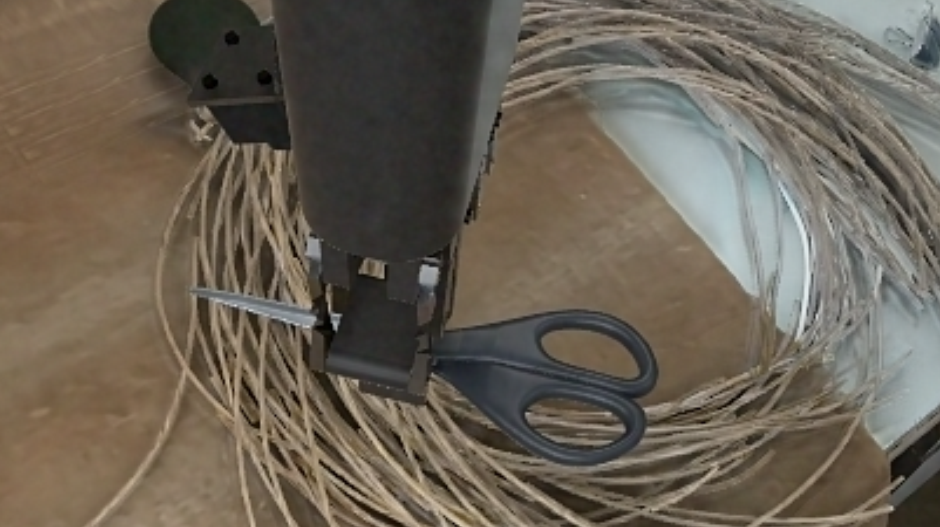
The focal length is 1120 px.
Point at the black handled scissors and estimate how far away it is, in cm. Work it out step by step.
Position in the image: (481, 364)
Edges: (455, 387), (653, 387)
Span in the image = 653 - 455 = 198 px
Actual span: about 6.9 cm
Depth = focal length * actual span / span in the image = 1120 * 6.9 / 198 = 39.0 cm
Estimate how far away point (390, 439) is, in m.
0.436
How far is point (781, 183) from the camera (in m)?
0.543
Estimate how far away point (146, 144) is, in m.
0.499
